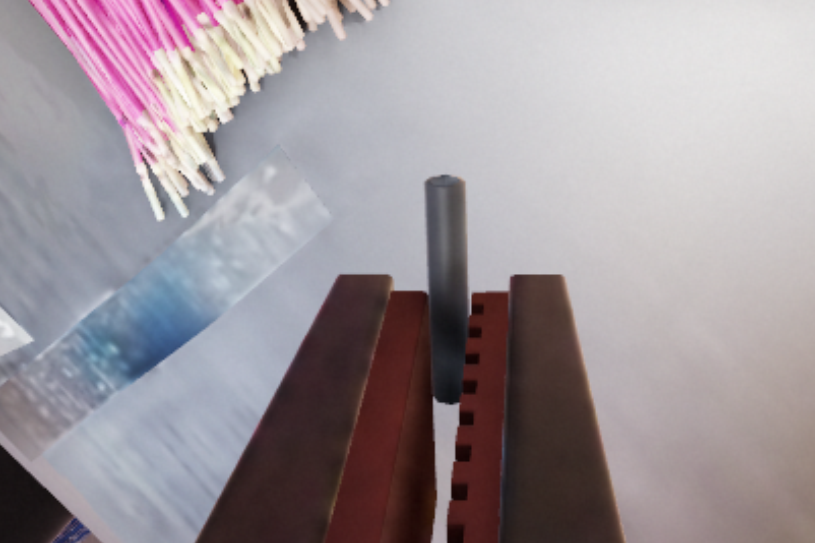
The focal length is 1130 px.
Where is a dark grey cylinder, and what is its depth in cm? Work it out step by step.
Pixel: (454, 228)
Edge pixels: (444, 175), (453, 404)
Apparent size = √((453 - 444)² + (404 - 175)²) = 229 px
Physical size ≈ 1.9 cm
Depth = focal length · physical size / apparent size = 1130 · 1.9 / 229 = 9.4 cm
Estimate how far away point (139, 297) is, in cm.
33.0
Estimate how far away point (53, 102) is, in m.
0.309
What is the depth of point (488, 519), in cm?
6.4
